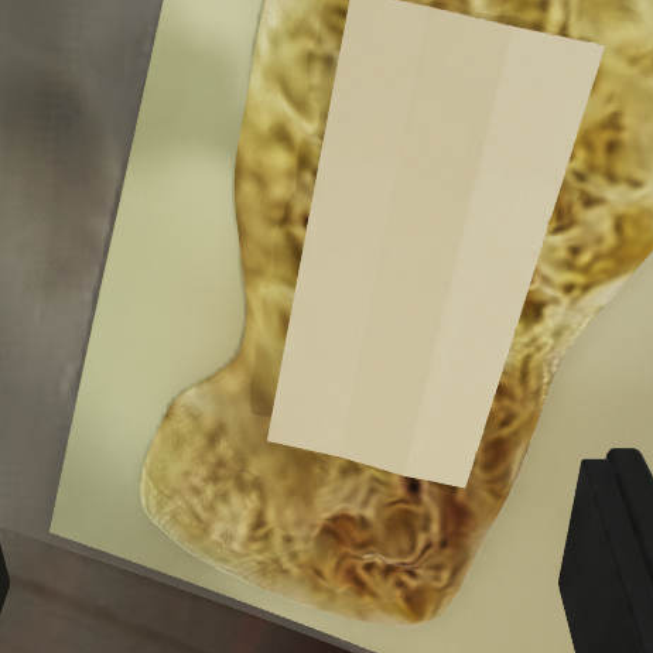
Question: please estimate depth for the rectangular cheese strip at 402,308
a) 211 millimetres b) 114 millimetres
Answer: a) 211 millimetres

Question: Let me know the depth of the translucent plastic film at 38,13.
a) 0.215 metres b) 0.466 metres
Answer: a) 0.215 metres

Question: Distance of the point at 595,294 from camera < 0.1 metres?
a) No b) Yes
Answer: a) No

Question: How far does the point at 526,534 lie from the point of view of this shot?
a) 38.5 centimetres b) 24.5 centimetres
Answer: b) 24.5 centimetres

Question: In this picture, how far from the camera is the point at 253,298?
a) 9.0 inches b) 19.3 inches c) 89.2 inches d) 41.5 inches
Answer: a) 9.0 inches

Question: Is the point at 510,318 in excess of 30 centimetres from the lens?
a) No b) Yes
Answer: a) No

